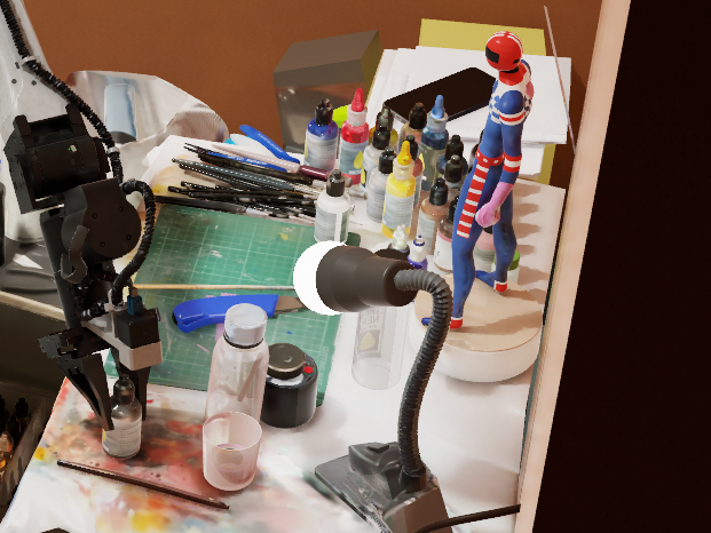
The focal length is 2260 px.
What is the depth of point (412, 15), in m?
3.257
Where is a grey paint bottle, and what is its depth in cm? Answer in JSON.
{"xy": [127, 422], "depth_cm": 210.0}
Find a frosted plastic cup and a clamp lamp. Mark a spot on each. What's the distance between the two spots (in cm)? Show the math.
Frosted plastic cup: pixel (215, 430), depth ~ 212.0 cm
Clamp lamp: pixel (349, 279), depth ~ 198.0 cm
Difference across the image ~ 18.6 cm
Depth difference = 212.0 - 198.0 = 14.0 cm
Distance = sqrt(difference across the image**2 + depth difference**2) = sqrt(18.6**2 + 14.0**2) = 23.3 cm
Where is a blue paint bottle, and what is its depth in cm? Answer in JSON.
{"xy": [323, 148], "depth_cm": 251.1}
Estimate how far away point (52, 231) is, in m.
2.093
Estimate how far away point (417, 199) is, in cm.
248.4
